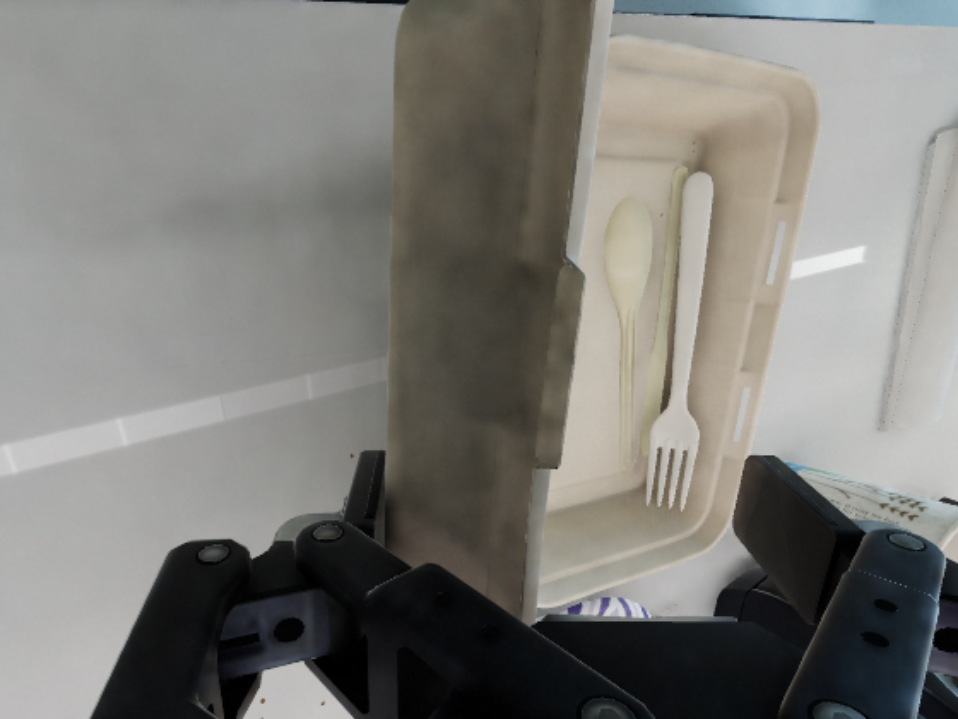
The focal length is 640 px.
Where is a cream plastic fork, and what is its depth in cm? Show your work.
Location: (666, 433)
Endpoints: (672, 448), (709, 176)
Size in pixels = sqrt((709 - 672)^2 + (448 - 176)^2) = 275 px
Actual size ≈ 13.9 cm
Distance = focal length * actual size / size in pixels = 640 * 13.9 / 275 = 32.3 cm
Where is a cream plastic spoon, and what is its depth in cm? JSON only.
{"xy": [628, 279], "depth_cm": 31.2}
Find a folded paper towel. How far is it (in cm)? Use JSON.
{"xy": [938, 307], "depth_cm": 48.0}
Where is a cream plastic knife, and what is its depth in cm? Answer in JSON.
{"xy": [649, 403], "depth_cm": 35.7}
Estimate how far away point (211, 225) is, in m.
0.219
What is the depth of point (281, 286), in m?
0.237
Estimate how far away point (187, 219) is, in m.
0.214
